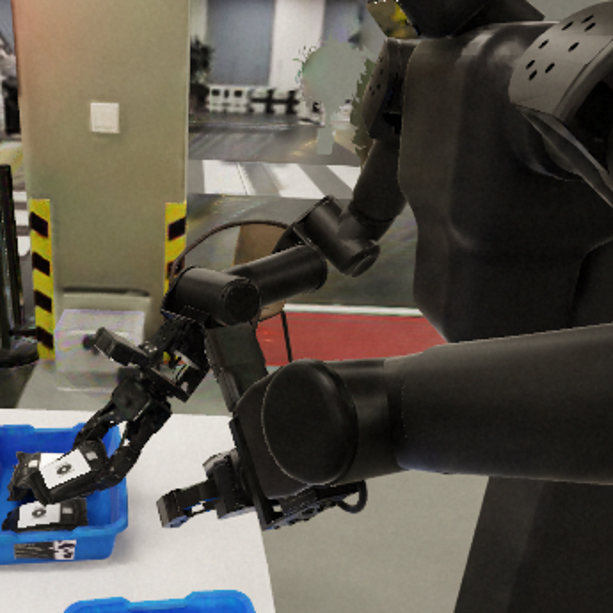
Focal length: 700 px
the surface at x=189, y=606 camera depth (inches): 33.3
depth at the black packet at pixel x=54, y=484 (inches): 36.4
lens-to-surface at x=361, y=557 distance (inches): 88.3
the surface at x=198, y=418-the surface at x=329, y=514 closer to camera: surface at x=198, y=418
